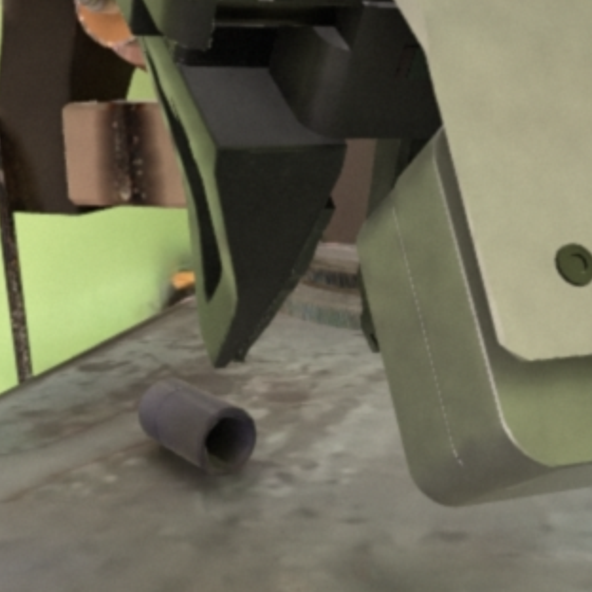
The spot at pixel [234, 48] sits 16 cm from the camera.
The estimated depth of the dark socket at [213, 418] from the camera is 25 cm.
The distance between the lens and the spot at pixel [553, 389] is 11 cm.
